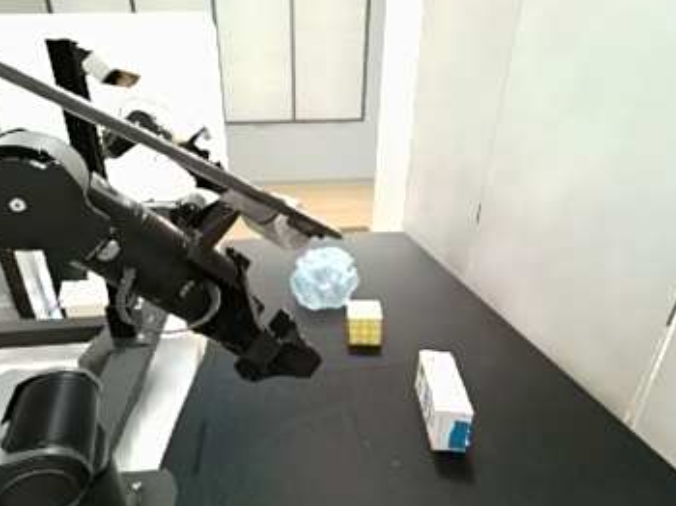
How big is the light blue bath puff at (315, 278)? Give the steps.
True size ≈ 14.2 cm
Endpoints: (290, 280), (357, 275)
Size in the image = sqrt((357 - 290)^2 + (280 - 275)^2) = 67 px
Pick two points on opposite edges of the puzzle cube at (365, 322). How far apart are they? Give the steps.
True size ≈ 7.4 cm
Endpoints: (365, 301), (365, 343)
Size in the image = 343 - 301 = 42 px
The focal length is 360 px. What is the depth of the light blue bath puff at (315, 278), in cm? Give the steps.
Distance = focal length * true size / size in the image = 360 * 14.2 / 67 = 76.3 cm
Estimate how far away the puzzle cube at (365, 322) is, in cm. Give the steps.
Distance = focal length * true size / size in the image = 360 * 7.4 / 42 = 63.4 cm
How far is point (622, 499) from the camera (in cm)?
38.3
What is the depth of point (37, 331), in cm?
66.8
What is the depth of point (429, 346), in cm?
62.8
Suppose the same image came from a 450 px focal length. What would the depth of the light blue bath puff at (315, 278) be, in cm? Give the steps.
Distance = focal length * true size / size in the image = 450 * 14.2 / 67 = 95.4 cm
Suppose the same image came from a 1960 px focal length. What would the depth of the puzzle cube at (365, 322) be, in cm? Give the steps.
Distance = focal length * true size / size in the image = 1960 * 7.4 / 42 = 345.3 cm
